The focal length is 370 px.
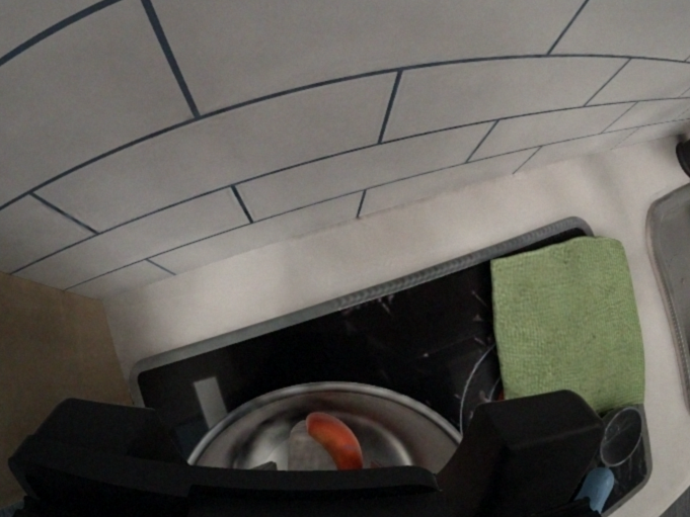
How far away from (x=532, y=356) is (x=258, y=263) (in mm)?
148

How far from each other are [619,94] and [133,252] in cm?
22.3

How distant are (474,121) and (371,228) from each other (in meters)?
0.082

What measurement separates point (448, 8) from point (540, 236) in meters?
0.159

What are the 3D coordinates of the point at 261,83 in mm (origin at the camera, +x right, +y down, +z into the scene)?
(-18, -38, 72)

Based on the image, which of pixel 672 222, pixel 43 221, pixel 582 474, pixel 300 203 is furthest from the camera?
pixel 672 222

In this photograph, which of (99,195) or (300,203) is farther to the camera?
(300,203)

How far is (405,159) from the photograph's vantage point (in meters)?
0.138

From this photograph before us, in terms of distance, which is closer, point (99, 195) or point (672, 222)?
point (99, 195)

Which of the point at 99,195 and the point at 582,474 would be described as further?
the point at 99,195

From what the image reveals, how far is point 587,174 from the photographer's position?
208mm

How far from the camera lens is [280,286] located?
17.9cm

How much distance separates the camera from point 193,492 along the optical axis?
3.4cm

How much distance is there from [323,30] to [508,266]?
15.3 cm

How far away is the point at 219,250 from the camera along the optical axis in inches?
6.53

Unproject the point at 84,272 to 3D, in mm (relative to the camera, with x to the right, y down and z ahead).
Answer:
(-109, 6, 128)

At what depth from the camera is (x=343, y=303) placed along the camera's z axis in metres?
0.174

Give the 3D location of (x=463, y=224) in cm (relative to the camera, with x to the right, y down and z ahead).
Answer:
(6.4, -1.9, 19.3)

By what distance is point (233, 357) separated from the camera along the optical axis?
16.5 cm

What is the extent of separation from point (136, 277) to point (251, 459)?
103 mm

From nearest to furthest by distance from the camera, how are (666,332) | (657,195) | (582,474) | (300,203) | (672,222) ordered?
(582,474) → (300,203) → (666,332) → (657,195) → (672,222)

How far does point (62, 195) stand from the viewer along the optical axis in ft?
0.254

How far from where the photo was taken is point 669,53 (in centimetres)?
9.4
